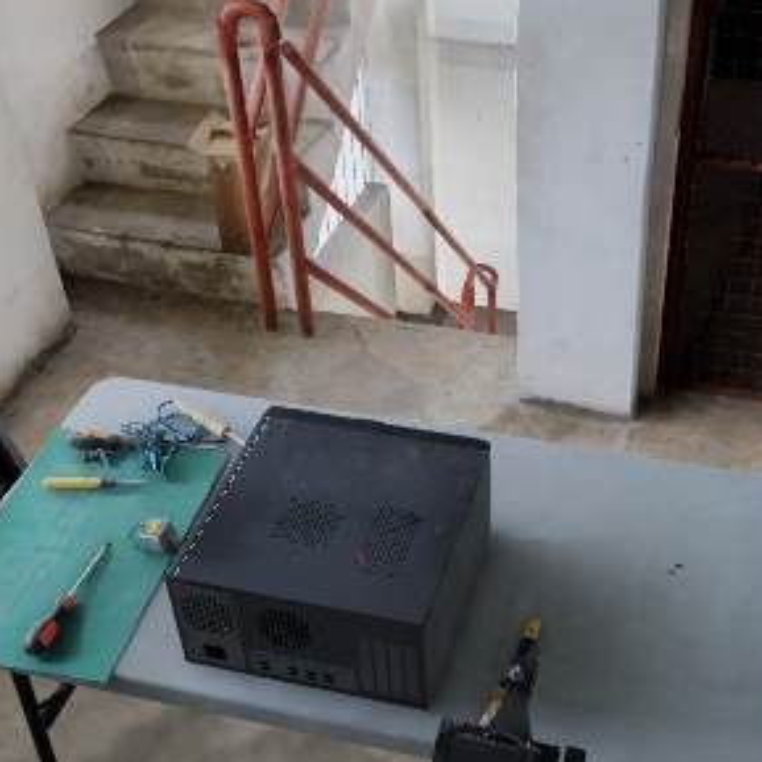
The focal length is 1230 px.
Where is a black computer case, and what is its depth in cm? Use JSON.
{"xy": [354, 581], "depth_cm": 155.5}
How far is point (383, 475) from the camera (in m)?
1.71
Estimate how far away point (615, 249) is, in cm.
283.6
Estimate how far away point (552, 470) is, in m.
1.97
